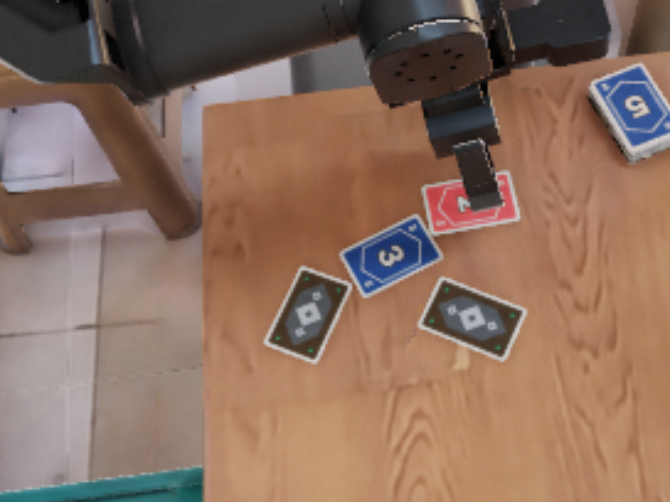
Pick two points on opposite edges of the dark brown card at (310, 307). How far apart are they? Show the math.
Real span ≈ 8.1 cm
Endpoints: (290, 353), (326, 275)
Apparent span = sqrt((326 - 290)^2 + (353 - 275)^2) = 86 px
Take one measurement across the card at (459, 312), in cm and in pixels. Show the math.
Real span ≈ 8.3 cm
Endpoints: (428, 300), (516, 336)
Apparent span = sqrt((516 - 428)^2 + (336 - 300)^2) = 95 px
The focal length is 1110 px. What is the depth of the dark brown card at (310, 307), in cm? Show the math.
Depth = focal length * real span / apparent span = 1110 * 8.1 / 86 = 104.5 cm
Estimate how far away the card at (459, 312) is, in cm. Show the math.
Depth = focal length * real span / apparent span = 1110 * 8.3 / 95 = 97.0 cm
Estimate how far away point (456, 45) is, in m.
0.675
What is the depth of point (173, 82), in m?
0.727
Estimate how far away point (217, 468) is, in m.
0.960
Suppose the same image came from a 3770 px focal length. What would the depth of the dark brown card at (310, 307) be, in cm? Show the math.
Depth = focal length * real span / apparent span = 3770 * 8.1 / 86 = 355.1 cm
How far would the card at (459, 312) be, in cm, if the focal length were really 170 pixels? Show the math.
Depth = focal length * real span / apparent span = 170 * 8.3 / 95 = 14.9 cm
